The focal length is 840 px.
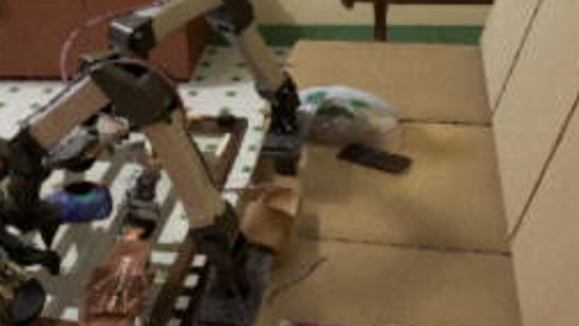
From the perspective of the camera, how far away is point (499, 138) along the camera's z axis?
2106mm

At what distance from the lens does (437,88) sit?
2.492 m

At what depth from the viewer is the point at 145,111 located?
4.240 ft

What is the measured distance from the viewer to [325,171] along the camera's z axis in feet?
6.785

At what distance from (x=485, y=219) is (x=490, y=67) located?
73.3cm

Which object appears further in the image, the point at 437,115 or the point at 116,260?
the point at 437,115

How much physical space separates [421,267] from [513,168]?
0.349m

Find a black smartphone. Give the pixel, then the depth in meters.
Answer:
(375,157), 2.105 meters

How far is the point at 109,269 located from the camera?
1520 millimetres

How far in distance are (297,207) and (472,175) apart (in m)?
0.470

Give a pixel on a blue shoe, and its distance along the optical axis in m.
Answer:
[76, 203], 1.662 m

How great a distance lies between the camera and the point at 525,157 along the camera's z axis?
6.010 ft

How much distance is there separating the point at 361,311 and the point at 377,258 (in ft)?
0.578

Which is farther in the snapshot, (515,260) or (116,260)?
(515,260)

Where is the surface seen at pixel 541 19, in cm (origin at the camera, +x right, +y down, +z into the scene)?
(59.3, -34.0, 204.5)

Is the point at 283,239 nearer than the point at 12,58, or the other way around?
the point at 283,239

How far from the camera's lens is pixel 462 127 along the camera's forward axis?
2.271 metres

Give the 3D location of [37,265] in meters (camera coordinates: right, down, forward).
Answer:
(-0.464, 0.189, 1.531)

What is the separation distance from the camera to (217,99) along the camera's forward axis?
326.3 cm
